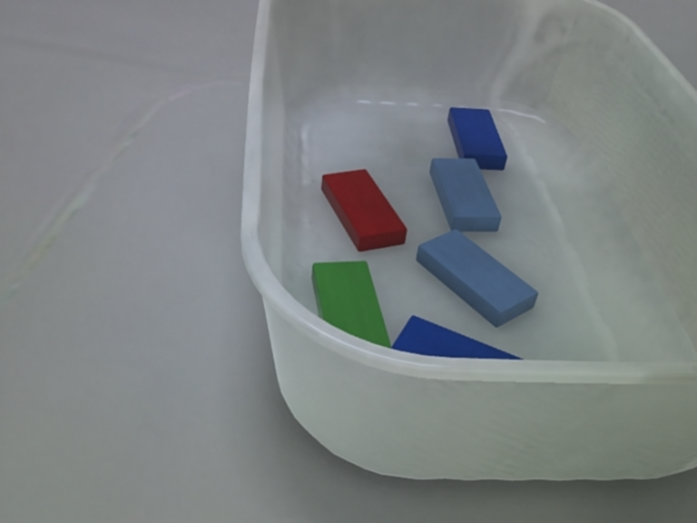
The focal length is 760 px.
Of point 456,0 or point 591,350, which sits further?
point 456,0

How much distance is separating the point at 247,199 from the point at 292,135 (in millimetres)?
140

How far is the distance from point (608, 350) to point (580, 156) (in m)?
0.12

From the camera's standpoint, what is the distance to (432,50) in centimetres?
36.5

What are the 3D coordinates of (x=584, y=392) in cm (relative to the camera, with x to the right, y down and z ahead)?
(5.4, 3.0, 17.4)

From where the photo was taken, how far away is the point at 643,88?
1.009 ft

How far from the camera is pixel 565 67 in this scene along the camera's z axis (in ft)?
1.18

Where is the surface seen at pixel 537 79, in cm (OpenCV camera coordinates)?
(9.2, -8.9, 36.9)

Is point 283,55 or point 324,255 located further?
point 283,55

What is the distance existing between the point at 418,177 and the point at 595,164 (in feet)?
0.26

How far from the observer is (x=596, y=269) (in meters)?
0.29

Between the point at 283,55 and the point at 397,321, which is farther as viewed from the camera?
the point at 283,55

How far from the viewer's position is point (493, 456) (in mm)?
196

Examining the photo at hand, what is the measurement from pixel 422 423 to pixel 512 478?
0.133 feet

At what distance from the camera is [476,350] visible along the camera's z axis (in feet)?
0.78

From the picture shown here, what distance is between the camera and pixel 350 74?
0.37 m

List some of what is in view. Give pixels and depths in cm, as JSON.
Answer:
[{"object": "dark blue domino", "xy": [484, 147], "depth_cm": 33.5}, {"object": "red domino", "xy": [361, 194], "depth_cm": 29.9}, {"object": "light blue domino", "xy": [472, 199], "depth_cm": 30.3}]

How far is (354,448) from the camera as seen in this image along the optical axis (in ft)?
0.65
